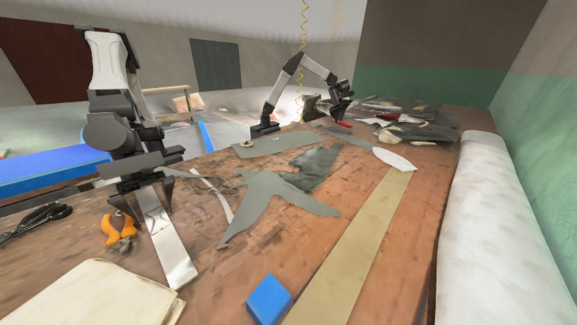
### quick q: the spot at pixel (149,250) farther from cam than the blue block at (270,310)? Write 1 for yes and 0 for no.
1

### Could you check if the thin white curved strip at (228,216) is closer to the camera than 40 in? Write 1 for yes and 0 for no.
1

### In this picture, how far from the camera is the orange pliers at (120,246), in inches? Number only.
14.7

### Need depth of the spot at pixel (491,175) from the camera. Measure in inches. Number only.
22.6

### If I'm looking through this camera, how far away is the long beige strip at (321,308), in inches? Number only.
11.5

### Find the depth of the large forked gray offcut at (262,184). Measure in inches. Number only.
23.6

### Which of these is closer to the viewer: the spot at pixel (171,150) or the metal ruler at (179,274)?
metal ruler at (179,274)

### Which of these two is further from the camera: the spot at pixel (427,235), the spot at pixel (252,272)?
spot at pixel (427,235)

